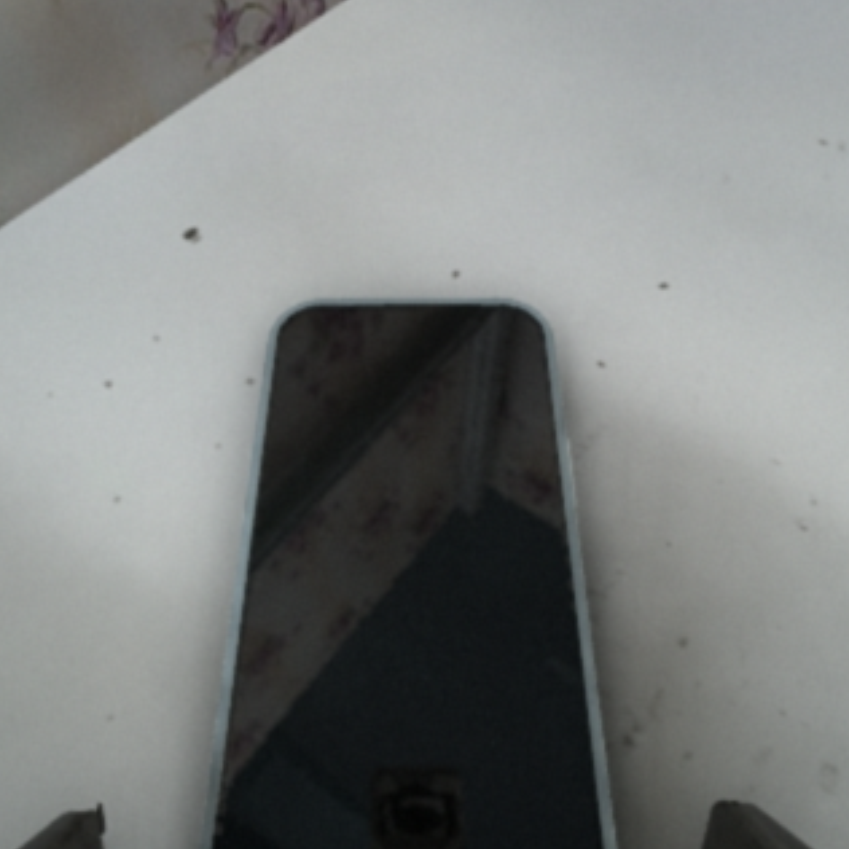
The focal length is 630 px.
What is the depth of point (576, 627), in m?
0.129
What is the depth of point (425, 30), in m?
0.243
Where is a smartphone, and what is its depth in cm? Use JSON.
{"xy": [479, 791], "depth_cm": 11.6}
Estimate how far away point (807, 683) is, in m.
0.134
